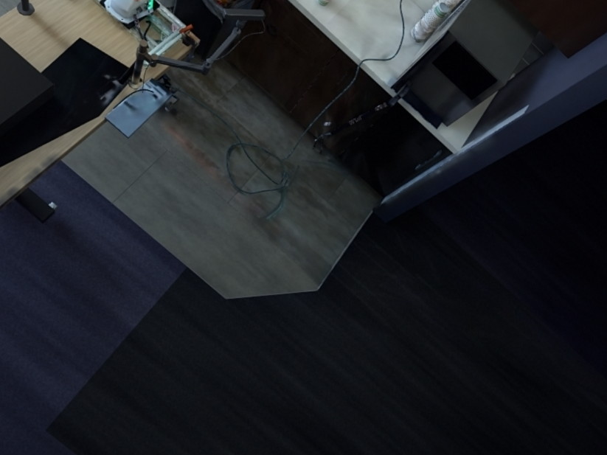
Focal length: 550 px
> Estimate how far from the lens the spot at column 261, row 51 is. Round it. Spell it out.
Three hundred twenty centimetres.
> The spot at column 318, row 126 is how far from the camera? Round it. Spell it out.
Three hundred forty-two centimetres.
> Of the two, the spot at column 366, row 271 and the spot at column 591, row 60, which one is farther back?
The spot at column 366, row 271.
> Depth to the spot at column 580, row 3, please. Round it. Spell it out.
Two hundred twenty-nine centimetres.
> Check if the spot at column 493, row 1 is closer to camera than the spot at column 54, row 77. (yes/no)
No.
